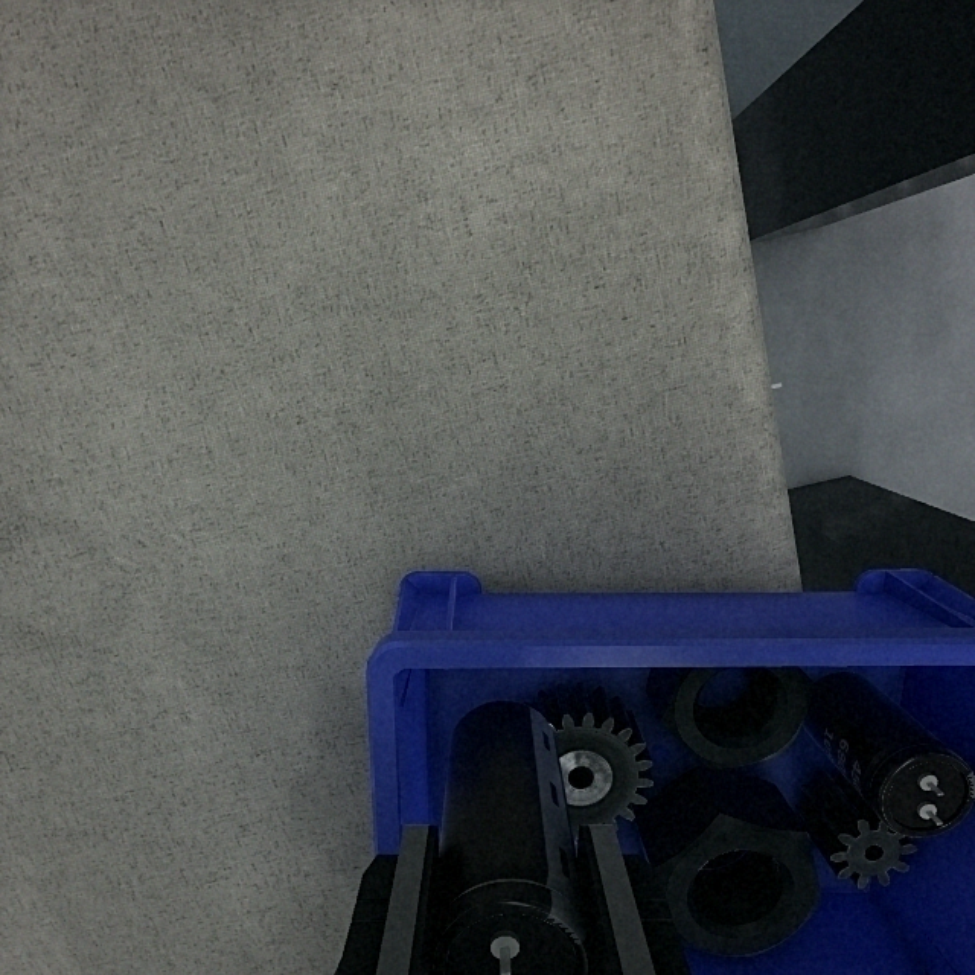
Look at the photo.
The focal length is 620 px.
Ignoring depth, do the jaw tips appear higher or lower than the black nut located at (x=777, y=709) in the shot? lower
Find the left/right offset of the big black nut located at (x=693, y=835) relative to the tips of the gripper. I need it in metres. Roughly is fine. right 0.07 metres
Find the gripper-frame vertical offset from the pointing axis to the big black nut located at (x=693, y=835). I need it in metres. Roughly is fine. down 0.06 metres
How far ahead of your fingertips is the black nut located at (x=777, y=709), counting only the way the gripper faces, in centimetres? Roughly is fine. 8 centimetres
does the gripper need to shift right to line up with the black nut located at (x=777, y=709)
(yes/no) yes
